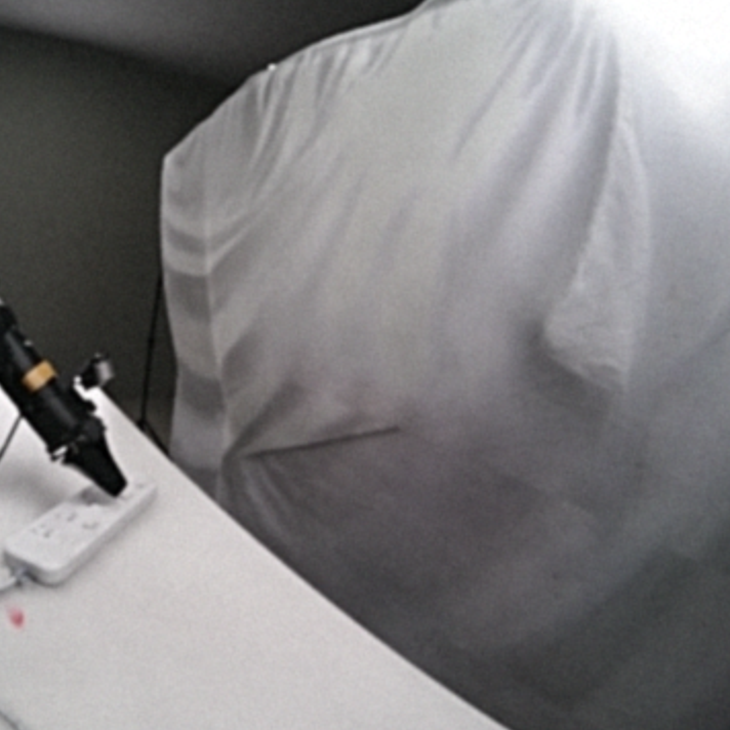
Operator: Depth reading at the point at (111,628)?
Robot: 29.7 centimetres
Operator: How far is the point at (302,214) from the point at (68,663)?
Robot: 78.9 centimetres
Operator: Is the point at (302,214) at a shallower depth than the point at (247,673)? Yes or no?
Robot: no
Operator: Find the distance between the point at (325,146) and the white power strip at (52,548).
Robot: 77.3 centimetres
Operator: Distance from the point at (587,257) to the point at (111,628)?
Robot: 58.9 centimetres
